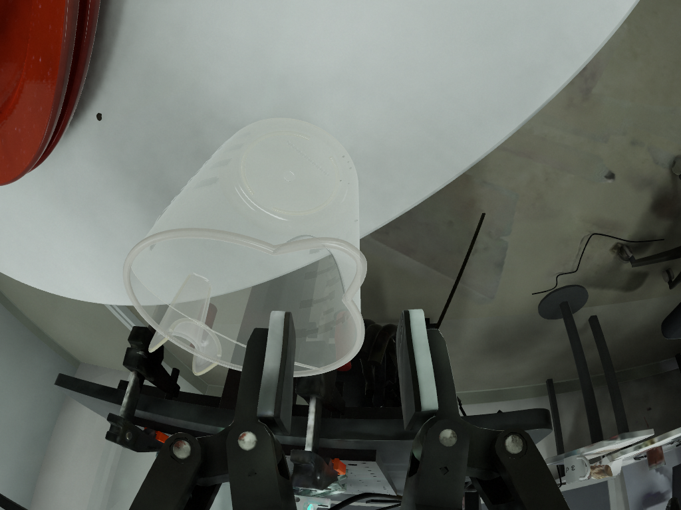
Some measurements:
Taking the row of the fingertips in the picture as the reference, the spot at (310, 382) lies below it.
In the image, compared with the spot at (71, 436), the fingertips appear higher.
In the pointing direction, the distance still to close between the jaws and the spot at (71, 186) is 9.3 cm.
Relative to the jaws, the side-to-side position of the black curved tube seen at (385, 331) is 5.4 cm to the right.
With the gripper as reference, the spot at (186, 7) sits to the left.
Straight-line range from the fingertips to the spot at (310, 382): 17.0 cm.
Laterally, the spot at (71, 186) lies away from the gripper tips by 18.4 cm to the left.
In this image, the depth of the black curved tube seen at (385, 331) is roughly 42.3 cm.
